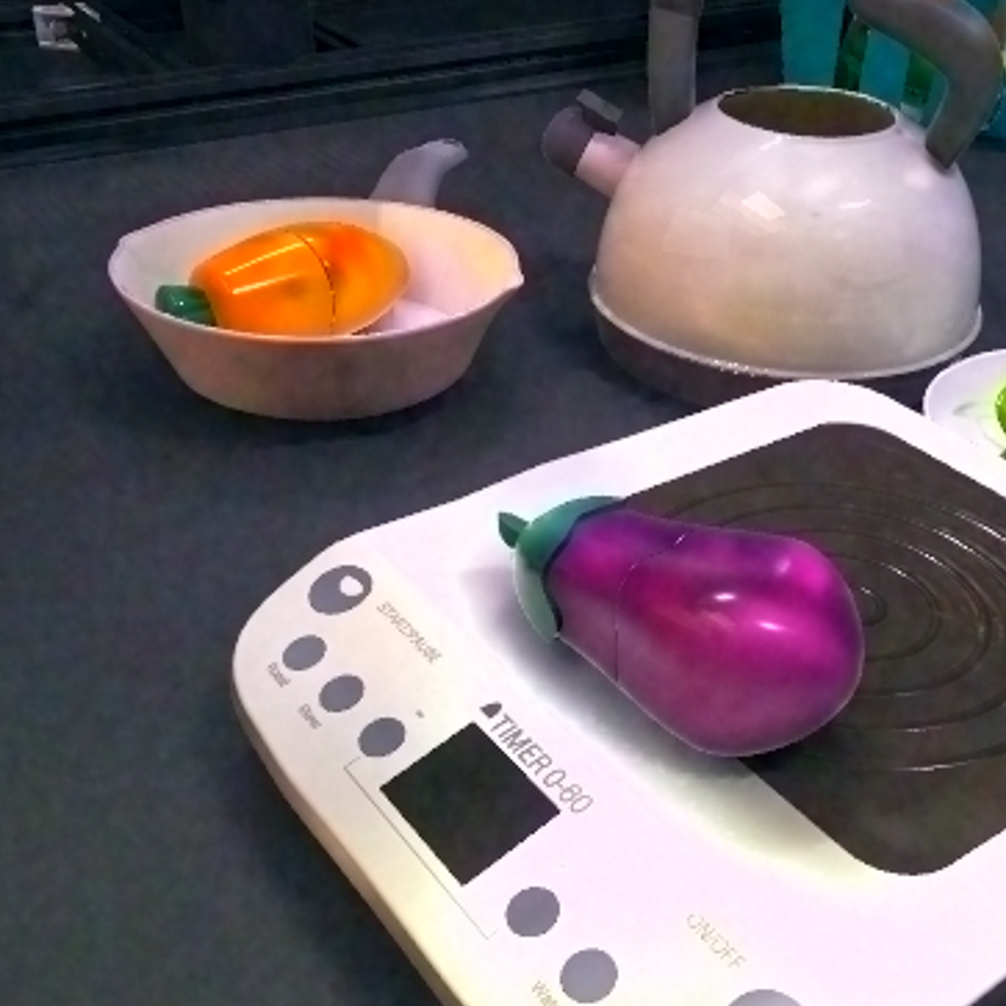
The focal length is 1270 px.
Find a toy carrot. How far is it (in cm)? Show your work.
Location: (375, 284)
Edge pixels: (330, 222), (377, 318)
Span in the image = √((377 - 330)² + (318 - 222)²) = 107 px
True span ≈ 3.2 cm
Depth = focal length × true span / span in the image = 1270 × 3.2 / 107 = 38.0 cm
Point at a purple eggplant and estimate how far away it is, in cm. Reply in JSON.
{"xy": [713, 630], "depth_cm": 20.0}
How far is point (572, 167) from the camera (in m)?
0.402
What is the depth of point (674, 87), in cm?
37.6
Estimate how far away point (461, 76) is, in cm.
65.1
